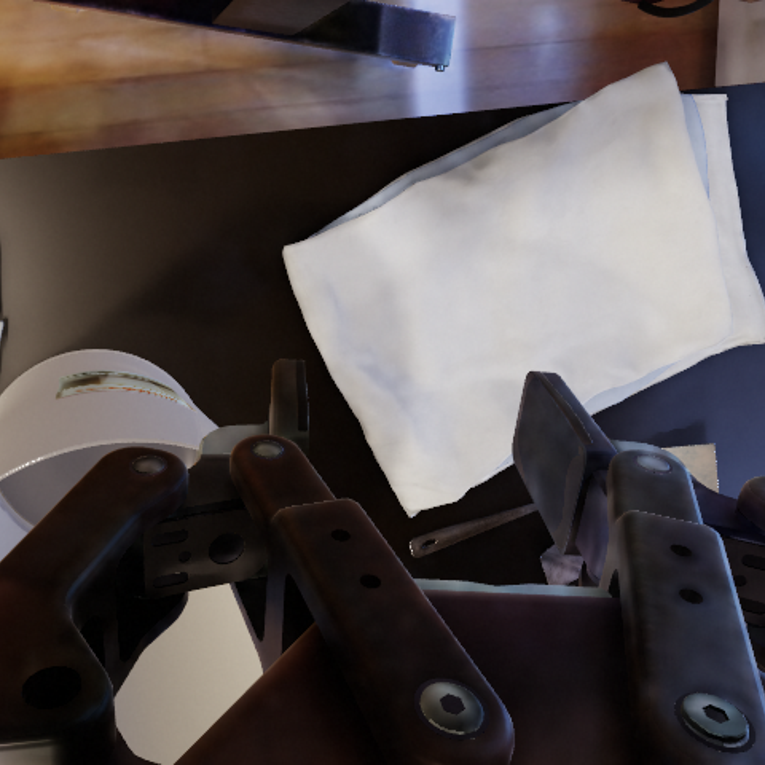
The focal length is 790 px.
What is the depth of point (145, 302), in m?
0.58
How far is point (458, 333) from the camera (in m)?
0.64
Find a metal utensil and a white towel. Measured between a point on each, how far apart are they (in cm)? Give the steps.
Metal utensil: at (418, 549), depth ≈ 68.8 cm
White towel: at (660, 263), depth ≈ 63.8 cm
Gap in the image plane ≈ 30.6 cm
Depth gap = 68.8 - 63.8 = 5.0 cm
Distance = √(gap in the image plane² + depth gap²) = √(30.6² + 5.0²) = 31.0 cm
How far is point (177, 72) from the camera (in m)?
1.25
